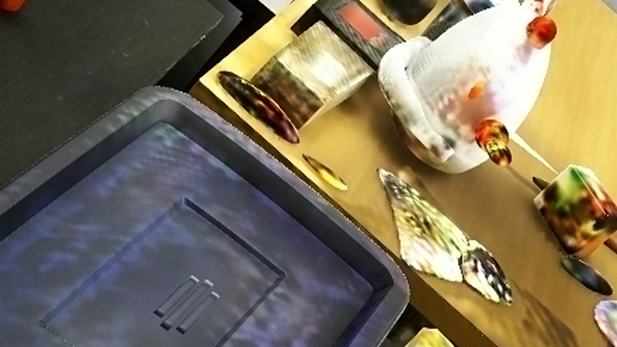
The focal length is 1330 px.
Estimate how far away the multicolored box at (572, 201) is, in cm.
160.9
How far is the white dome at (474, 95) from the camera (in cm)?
149.4
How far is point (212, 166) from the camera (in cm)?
102.1
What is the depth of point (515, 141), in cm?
176.5
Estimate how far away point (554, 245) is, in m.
1.611
